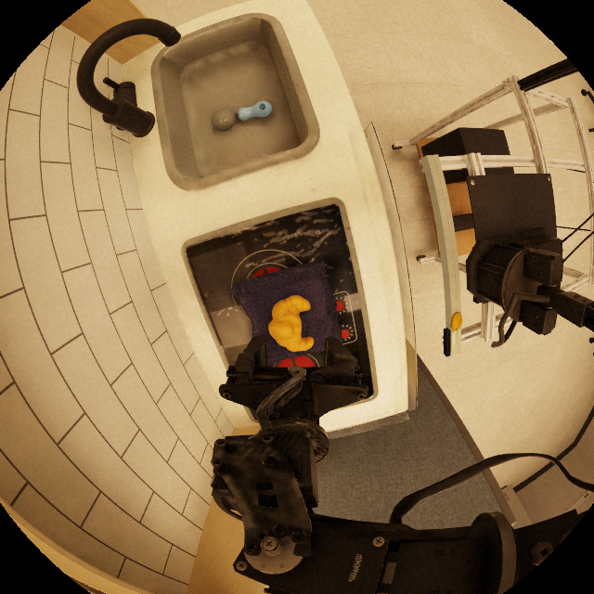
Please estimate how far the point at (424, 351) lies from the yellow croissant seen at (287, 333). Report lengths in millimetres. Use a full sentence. distance from the point at (424, 351) to the yellow croissant seen at (287, 333) is roughly 1055 millimetres
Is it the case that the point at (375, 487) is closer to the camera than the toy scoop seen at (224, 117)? no
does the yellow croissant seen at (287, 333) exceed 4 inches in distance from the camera yes
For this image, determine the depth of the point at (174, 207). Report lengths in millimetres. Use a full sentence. Looking through the camera, the point at (174, 207) is about 252 millimetres away.
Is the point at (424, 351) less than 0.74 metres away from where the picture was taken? no
